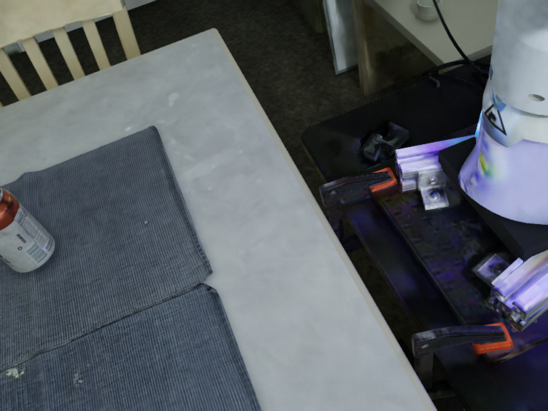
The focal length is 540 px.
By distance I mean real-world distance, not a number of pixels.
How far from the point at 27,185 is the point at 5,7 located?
0.42 metres

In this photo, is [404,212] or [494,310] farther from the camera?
[404,212]

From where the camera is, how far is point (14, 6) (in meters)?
1.04

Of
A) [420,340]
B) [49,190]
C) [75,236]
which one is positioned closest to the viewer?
[420,340]

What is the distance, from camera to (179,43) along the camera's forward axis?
1039 millimetres

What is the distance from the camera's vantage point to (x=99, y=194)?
2.656 ft

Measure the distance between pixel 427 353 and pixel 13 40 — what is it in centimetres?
96.9

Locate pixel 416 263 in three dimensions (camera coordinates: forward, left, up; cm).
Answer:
(65.9, -17.3, -7.1)

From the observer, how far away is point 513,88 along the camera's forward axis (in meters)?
0.48

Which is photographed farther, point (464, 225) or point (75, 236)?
point (75, 236)

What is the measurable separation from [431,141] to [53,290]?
21.96 inches

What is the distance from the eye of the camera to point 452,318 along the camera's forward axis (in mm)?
606

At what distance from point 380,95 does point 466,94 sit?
1.17 meters

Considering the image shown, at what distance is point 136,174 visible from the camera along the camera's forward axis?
2.697 ft

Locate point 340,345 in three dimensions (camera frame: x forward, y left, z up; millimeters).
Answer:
(589, -72, -152)

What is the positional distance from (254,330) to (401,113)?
414mm

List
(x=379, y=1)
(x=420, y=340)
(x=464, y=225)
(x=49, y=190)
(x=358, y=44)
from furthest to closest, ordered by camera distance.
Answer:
(x=358, y=44) > (x=379, y=1) > (x=49, y=190) > (x=464, y=225) > (x=420, y=340)

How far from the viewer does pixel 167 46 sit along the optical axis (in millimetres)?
1041

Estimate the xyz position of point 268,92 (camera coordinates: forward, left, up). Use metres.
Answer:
(2.107, 0.021, 0.439)

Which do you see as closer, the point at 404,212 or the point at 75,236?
the point at 404,212

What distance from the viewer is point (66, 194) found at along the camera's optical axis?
0.82 metres

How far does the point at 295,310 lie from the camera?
0.63 m

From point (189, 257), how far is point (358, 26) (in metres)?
1.30
